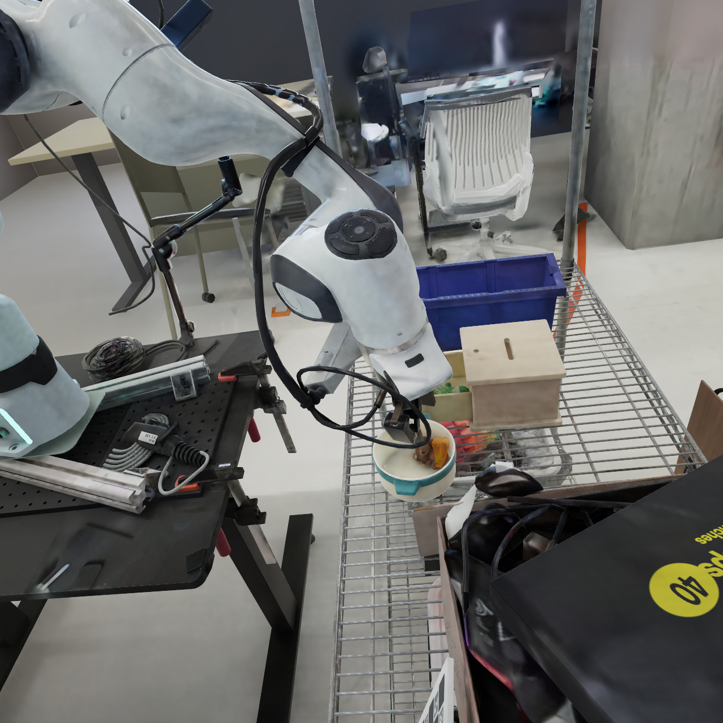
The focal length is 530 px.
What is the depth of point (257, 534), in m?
0.898
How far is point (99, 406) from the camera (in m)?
1.015
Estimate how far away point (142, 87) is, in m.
0.510
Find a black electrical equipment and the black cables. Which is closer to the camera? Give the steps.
Black electrical equipment: pixel (168, 442), depth: about 87.0 cm
Black cables: pixel (610, 506), depth: about 50.8 cm
Comparison: 50.8 < 87.0
Closer to the camera: black cables
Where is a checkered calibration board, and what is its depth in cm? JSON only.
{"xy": [440, 696], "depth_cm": 40.8}
